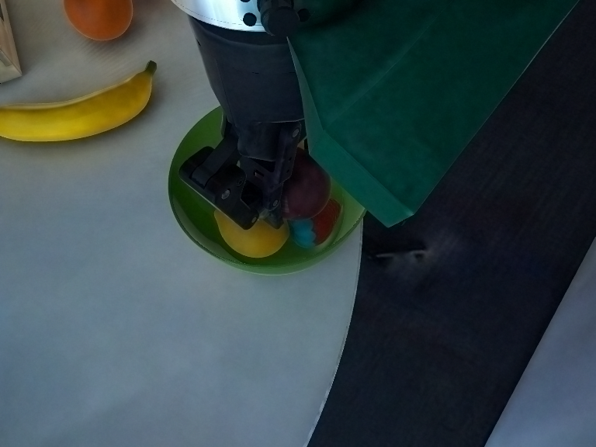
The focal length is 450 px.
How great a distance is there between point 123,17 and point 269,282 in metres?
0.34

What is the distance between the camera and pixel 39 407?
346 mm

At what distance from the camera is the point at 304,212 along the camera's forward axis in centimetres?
30.6

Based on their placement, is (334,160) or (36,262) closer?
(334,160)

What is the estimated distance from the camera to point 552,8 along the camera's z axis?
6.17 inches

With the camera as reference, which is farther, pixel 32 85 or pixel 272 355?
pixel 32 85

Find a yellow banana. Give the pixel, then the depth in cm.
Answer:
(61, 123), 43.2 cm

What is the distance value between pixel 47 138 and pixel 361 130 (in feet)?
1.36

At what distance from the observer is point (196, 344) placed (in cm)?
36.1

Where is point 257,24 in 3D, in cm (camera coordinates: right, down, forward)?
(-1.4, -6.6, 14.9)

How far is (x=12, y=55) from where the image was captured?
505 millimetres

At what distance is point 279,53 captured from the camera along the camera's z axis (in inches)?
6.57

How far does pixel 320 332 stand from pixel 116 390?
0.17 meters

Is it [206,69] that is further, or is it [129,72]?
[129,72]

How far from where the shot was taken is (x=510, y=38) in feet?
0.49

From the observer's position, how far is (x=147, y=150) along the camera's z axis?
1.479 feet

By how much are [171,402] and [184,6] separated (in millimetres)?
288

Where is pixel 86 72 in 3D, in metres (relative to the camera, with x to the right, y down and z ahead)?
(-0.238, -0.170, 0.505)
